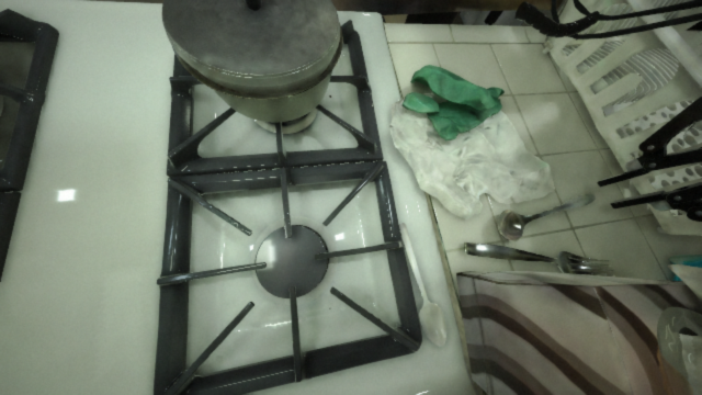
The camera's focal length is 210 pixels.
From where the camera stands, is the surface at (386, 60) or the white spoon at (432, 316) closer? white spoon at (432, 316)
The crumpled white sheet at (466, 159) and the silver utensil at (512, 233): distance? In centimeters, please. 11.0
what depth is the crumpled white sheet at (466, 159) at
In centimeters, please. 28.2
Any idea how far the burner grate at (179, 135) is from the surface at (602, 166)? In centimeters, please. 60.0
Estimate how far from the lens the burner grate at (179, 135) is. In centimeters, please. 25.0
